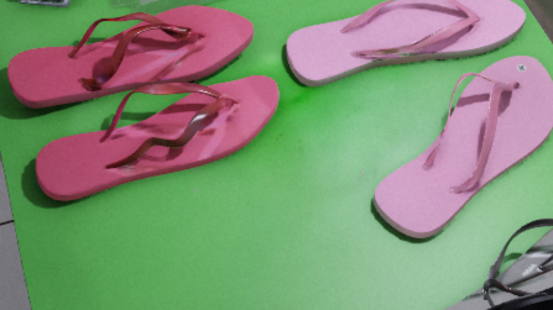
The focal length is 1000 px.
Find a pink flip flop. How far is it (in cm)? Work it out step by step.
Location: (45, 75)
Edge pixels: (7, 74), (253, 31)
Size in pixels = √((253 - 7)² + (74 - 31)²) = 250 px
Actual size ≈ 24.3 cm
Depth = focal length × actual size / size in pixels = 1000 × 24.3 / 250 = 97.2 cm
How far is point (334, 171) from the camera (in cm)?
96.0
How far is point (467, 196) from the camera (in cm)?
93.9
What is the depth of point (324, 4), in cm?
109.3
